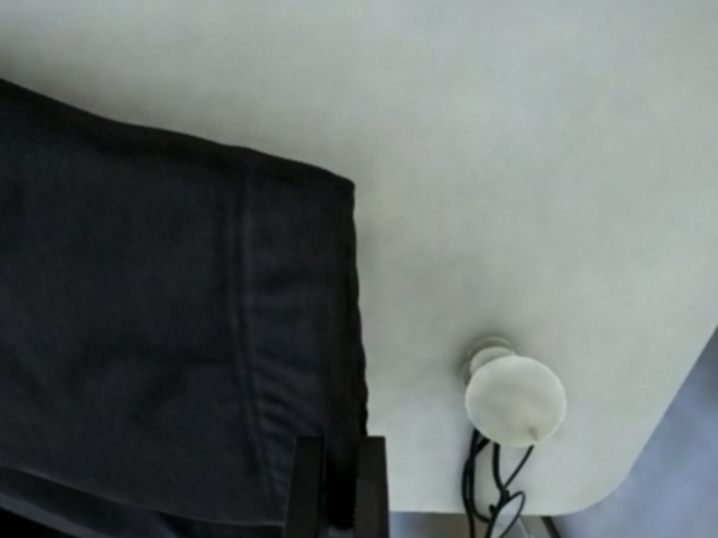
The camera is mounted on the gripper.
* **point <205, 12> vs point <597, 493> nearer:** point <205, 12>
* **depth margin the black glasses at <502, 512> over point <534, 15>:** 4.2 inches
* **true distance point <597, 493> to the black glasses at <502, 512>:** 3.3 inches
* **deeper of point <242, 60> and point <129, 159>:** point <242, 60>
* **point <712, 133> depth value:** 8.9 inches
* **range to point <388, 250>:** 9.3 inches
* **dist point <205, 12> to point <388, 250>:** 5.0 inches
